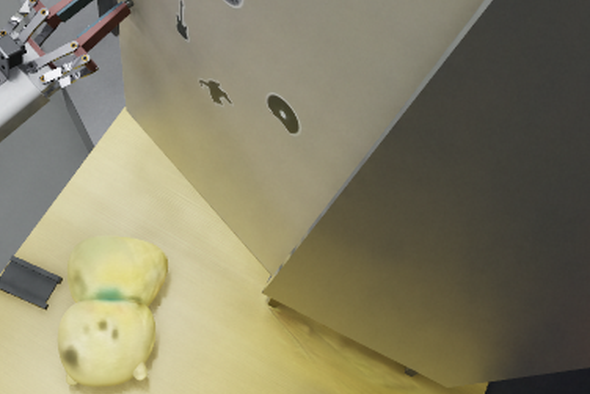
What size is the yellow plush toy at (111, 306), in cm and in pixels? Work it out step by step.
Actual size: about 21.5 cm
Opposite edges: (100, 385), (121, 237)
Size in pixels = sqrt((121 - 100)^2 + (385 - 237)^2) = 149 px
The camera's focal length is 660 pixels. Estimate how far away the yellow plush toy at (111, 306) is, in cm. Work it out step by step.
Depth = focal length * actual size / size in pixels = 660 * 21.5 / 149 = 95.2 cm
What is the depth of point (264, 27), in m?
0.547
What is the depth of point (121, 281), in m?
0.984
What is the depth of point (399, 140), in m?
0.457
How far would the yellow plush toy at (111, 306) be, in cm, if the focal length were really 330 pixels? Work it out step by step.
Depth = focal length * actual size / size in pixels = 330 * 21.5 / 149 = 47.6 cm
